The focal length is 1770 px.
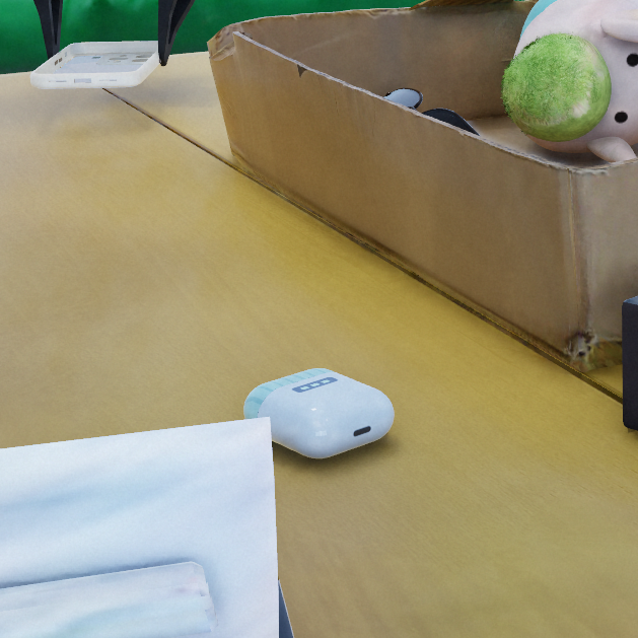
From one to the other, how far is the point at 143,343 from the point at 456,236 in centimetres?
14.6

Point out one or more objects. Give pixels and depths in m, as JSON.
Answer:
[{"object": "earbud case", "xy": [358, 416], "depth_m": 0.626}, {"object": "white rimmed phone case", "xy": [128, 69], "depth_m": 1.254}]

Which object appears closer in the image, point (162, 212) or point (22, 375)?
point (22, 375)

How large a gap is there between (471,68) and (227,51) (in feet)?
0.548

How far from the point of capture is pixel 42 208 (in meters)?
0.994

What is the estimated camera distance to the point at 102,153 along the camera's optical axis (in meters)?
1.123

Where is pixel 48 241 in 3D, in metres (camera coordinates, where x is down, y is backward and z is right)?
(-0.040, -0.925, -0.141)

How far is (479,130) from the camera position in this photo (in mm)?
1115

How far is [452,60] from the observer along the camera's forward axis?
1134 mm

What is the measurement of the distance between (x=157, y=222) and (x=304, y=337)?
218 millimetres

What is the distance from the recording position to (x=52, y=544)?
0.262 m

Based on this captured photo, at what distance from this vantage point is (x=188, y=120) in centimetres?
121.4

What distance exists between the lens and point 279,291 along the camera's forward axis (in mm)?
825

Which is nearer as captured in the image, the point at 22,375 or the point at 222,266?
the point at 22,375

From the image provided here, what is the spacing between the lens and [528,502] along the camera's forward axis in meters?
0.587

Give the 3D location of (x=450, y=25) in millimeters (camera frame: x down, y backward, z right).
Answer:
(-186, -1128, 84)

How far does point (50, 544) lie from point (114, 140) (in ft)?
3.002

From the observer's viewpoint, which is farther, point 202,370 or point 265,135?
point 265,135
